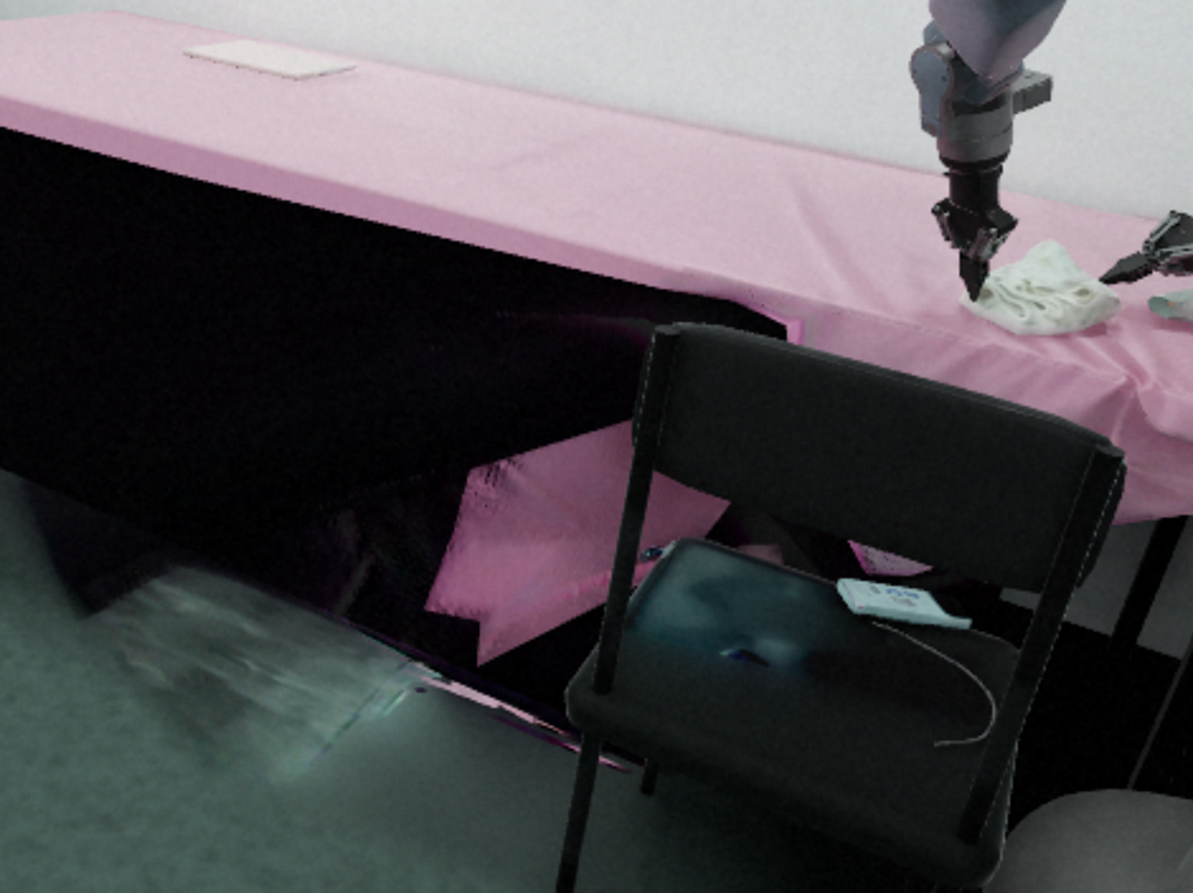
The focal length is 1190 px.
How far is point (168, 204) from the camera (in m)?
1.85
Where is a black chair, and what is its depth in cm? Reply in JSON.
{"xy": [973, 493], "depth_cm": 98.0}
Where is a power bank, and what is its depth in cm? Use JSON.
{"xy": [948, 607], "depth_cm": 139.8}
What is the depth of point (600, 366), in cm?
158.1
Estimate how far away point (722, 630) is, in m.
1.33
